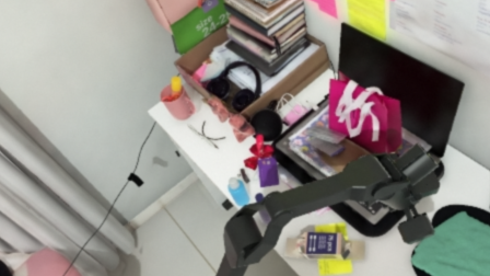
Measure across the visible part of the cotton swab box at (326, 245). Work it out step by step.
Physical size ≈ 19.1 cm
Opposite edges: (285, 244), (365, 247)
Size in the image = √((365 − 285)² + (247 − 244)²) = 80 px
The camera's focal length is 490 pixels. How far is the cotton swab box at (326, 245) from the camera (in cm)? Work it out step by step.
Distance from the camera = focal length × physical size / size in the image = 490 × 19.1 / 80 = 117.0 cm
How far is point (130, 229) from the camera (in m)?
2.23
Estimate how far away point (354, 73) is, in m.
1.33
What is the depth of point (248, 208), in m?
0.87
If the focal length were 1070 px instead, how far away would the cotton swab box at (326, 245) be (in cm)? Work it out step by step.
Distance from the camera = focal length × physical size / size in the image = 1070 × 19.1 / 80 = 255.5 cm
